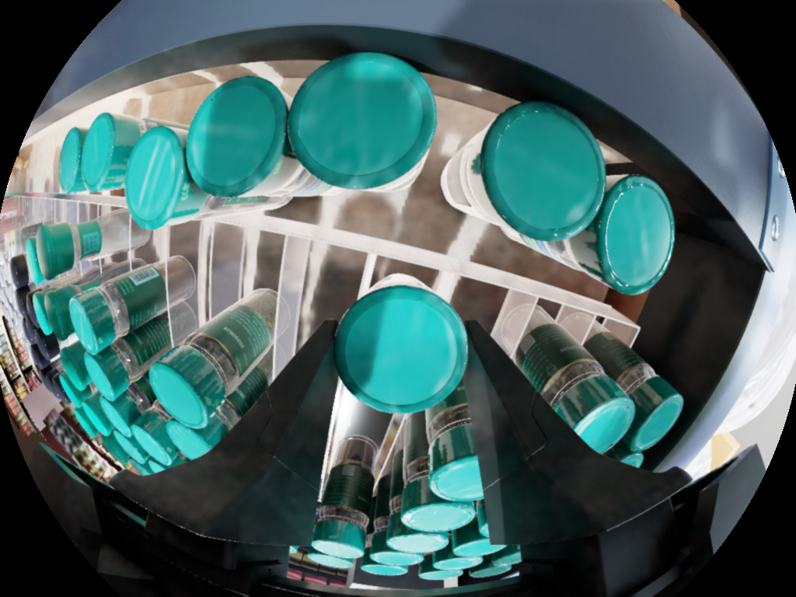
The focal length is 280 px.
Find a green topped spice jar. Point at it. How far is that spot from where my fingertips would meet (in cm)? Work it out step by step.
Where the fingertips would meet: at (394, 330), depth ≈ 9.5 cm
Green topped spice jar: at (426, 346), depth ≈ 8.2 cm
Ahead = object depth - fingertip depth = 8.2 - 9.5 = -1.3 cm
Right of the fingertips ≈ 0.9 cm
Down from the fingertips ≈ 0.3 cm
Total distance = √(ahead² + right² + down²) = √((-1.3)² + 0.9² + 0.3²) = 1.6 cm
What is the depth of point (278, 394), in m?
0.06
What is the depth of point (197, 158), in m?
0.07
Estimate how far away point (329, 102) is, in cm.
6.1
